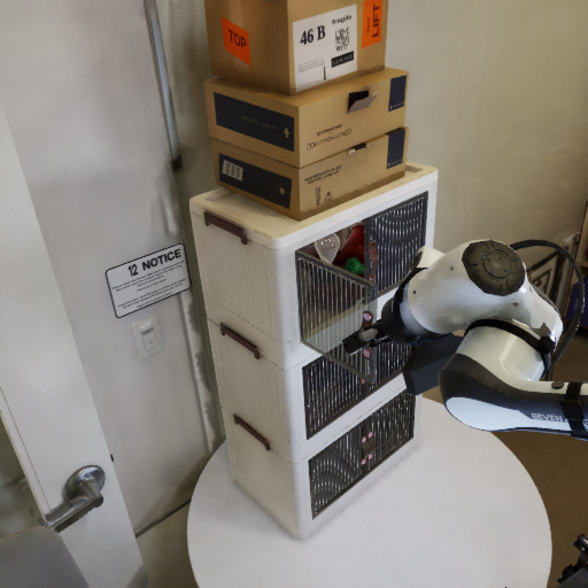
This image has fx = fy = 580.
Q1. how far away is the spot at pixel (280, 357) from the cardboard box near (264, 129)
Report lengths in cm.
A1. 43.7

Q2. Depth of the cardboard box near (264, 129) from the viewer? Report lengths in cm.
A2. 105.9

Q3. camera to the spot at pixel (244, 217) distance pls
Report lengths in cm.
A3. 109.6

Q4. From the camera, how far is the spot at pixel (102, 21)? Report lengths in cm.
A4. 111.0

